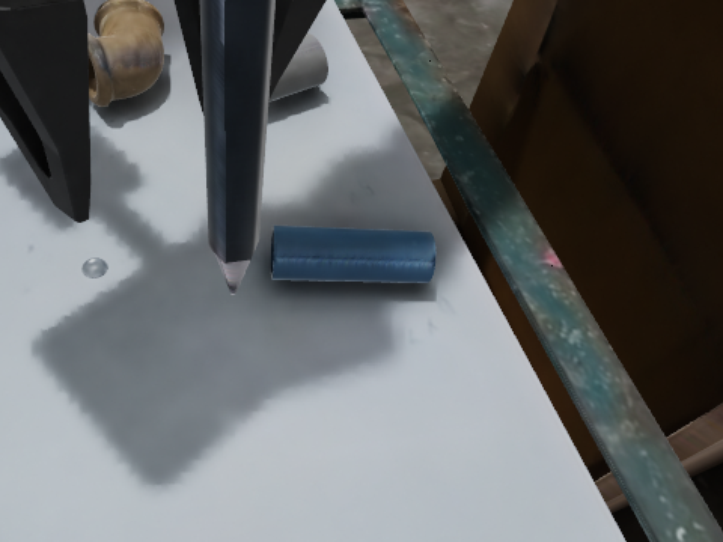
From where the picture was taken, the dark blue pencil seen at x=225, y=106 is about 3 in away.
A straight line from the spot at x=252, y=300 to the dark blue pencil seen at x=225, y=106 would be 8 in long.
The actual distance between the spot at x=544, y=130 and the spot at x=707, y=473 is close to 29 in.
